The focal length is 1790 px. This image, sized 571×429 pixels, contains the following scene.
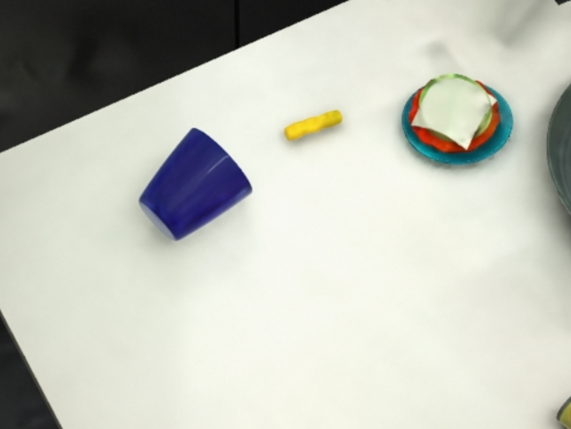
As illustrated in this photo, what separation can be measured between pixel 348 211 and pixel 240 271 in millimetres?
114

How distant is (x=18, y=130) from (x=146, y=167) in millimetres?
990

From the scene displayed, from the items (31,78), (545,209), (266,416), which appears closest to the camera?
(266,416)

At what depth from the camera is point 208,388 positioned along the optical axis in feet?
4.942

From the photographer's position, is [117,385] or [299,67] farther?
[299,67]

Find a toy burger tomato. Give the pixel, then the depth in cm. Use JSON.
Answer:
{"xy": [421, 134], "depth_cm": 162.6}

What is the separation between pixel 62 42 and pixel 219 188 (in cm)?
118.3

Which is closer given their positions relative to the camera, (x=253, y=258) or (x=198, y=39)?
(x=253, y=258)

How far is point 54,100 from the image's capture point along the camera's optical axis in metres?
2.616

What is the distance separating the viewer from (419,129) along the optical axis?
5.343 feet

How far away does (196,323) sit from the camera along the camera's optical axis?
5.058 ft

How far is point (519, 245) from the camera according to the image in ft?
5.171

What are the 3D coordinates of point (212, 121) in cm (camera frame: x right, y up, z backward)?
(-6.8, 8.6, -166.2)

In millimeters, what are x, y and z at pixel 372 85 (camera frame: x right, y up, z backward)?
(81, 120, -1679)

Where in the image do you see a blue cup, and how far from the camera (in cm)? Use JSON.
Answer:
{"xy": [180, 210], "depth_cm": 154.7}

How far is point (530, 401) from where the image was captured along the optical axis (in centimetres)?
149.0

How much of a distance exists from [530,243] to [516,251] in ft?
0.049

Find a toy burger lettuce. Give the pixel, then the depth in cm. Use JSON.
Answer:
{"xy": [426, 88], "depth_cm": 163.5}

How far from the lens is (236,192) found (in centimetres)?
156.2

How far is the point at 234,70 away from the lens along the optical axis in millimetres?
1694
